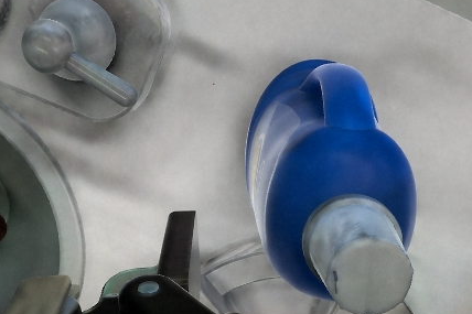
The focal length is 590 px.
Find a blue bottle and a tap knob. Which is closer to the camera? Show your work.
Blue bottle: pixel (334, 131), depth ≈ 15.7 cm
Tap knob: pixel (63, 51), depth ≈ 18.1 cm
Depths: 15.7 < 18.1
Closer to the camera: blue bottle
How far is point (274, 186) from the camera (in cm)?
16.4
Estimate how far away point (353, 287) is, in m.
0.13
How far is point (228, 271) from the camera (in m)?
0.25
